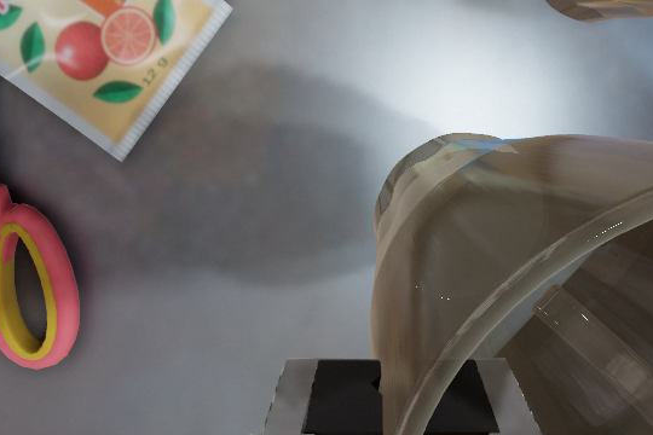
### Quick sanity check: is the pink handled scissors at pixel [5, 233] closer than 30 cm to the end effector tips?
Yes

